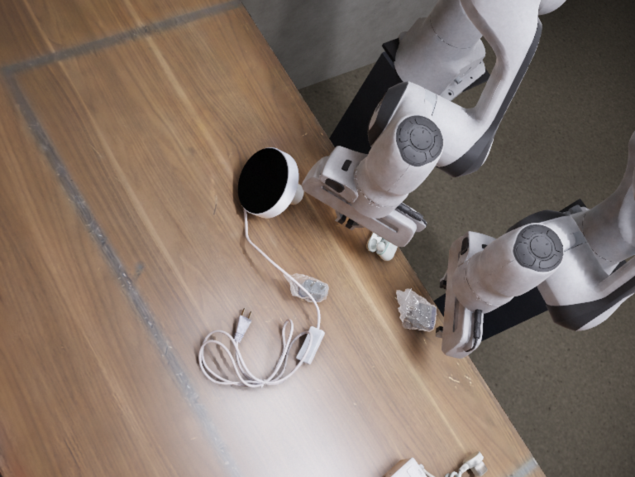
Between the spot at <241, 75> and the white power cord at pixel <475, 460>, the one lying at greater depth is the spot at <241, 75>.
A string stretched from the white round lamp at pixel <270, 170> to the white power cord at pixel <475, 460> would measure 59 cm.
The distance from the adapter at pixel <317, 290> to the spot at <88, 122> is 49 cm.
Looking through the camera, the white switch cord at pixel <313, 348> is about 109 cm away.
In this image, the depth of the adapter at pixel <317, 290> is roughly 110 cm.
